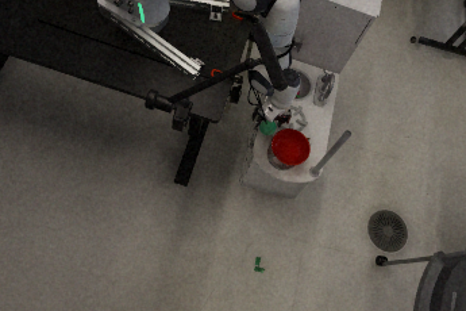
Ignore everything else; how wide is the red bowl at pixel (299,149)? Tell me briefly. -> Width-wise, the red bowl at pixel (299,149) comes in at 0.16 meters.
